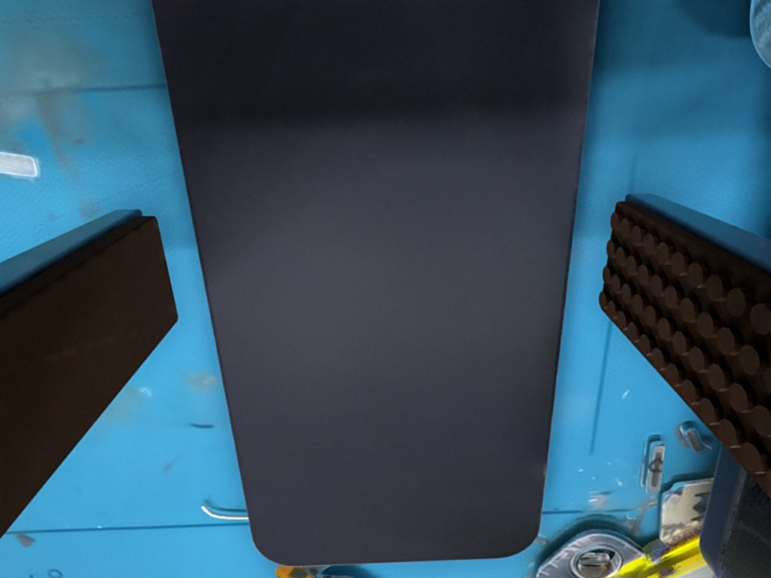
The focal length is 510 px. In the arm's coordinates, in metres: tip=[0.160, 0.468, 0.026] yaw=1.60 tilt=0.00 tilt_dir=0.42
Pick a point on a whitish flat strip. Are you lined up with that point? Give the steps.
Whitish flat strip: at (19, 164)
Spot straight below the gripper: (384, 232)
Gap right in the image ≈ -0.074 m
Gap up in the image ≈ 0.016 m
Image right, in the arm's axes = (cos(yaw), sin(yaw)) = (cos(1.60), sin(1.60)) = (-0.029, 1.000)
Image up, in the arm's axes = (-sin(yaw), cos(yaw)) = (-1.000, -0.029)
Move = gap right · image right + gap up · image up = -0.074 · (-0.029, 1.000) + 0.016 · (-1.000, -0.029) = (-0.014, -0.074) m
New position = tip + move = (0.160, 0.468) + (-0.014, -0.074) = (0.146, 0.394) m
Distance to move = √((-0.014)² + (-0.074)²) = 0.075 m
Lined up (within 0.02 m)? 0.075 ≥ 0.02, so no
